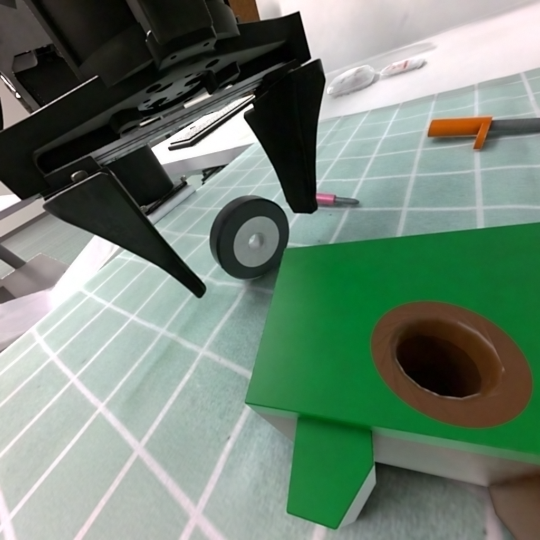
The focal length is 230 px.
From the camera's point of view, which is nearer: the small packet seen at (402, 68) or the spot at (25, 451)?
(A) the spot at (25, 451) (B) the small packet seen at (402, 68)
(A) the spot at (25, 451)
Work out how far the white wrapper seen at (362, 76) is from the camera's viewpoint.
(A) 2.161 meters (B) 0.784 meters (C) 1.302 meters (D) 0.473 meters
(D) 0.473 meters
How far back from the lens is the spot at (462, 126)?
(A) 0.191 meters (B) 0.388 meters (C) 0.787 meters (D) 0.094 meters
(A) 0.191 meters
